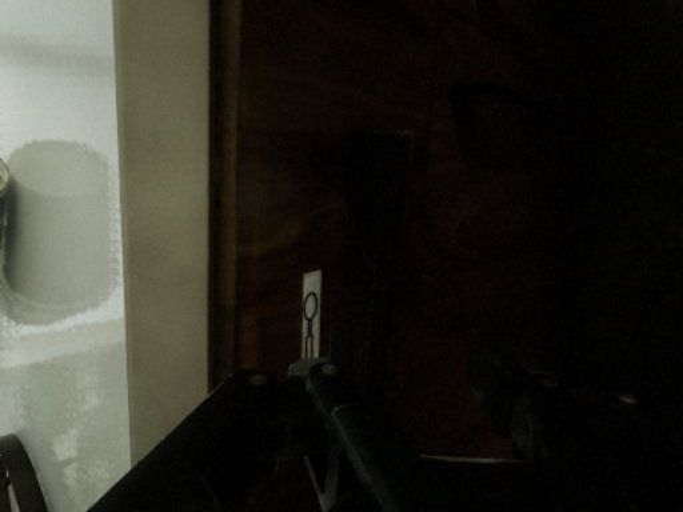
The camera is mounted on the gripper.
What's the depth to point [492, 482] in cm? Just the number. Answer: 8.5
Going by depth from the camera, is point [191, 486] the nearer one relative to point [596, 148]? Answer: yes
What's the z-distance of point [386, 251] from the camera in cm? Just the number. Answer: 22.4
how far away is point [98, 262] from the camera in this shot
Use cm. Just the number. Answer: 19.1
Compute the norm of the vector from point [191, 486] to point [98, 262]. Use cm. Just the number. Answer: 14.6
